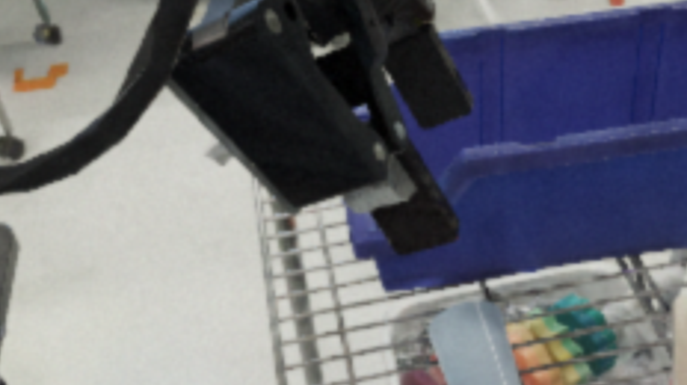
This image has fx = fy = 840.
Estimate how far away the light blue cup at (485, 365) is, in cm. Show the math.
Actual size ≈ 4.2 cm
Edge pixels: (444, 377), (511, 358)
Size in the image = √((511 − 444)² + (377 − 358)²) = 70 px
Distance from the camera = focal length × actual size ÷ size in the image = 840 × 4.2 ÷ 70 = 50.4 cm
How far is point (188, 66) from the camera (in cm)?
19.0
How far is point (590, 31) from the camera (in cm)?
60.9
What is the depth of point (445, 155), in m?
0.65
